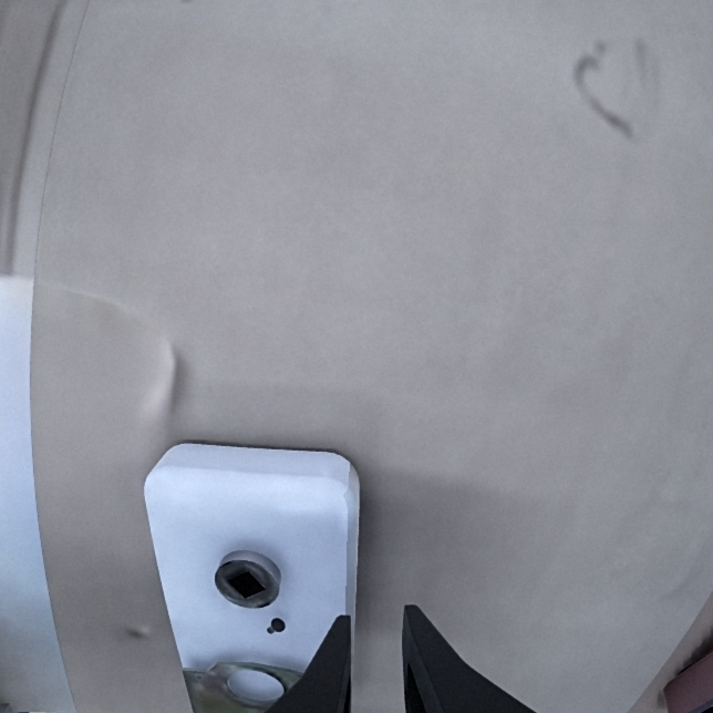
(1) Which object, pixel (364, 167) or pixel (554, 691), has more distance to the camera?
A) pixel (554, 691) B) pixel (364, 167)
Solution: A
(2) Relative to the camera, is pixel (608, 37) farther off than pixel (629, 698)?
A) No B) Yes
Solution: A
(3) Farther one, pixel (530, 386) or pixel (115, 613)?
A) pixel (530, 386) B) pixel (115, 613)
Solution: B
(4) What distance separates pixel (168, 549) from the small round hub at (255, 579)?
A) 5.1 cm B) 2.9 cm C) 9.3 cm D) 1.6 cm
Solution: B
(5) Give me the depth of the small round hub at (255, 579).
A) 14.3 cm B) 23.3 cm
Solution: A
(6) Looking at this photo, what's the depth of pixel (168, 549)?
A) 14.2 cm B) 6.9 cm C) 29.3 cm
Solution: A
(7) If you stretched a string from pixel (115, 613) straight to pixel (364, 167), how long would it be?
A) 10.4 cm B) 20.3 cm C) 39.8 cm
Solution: B
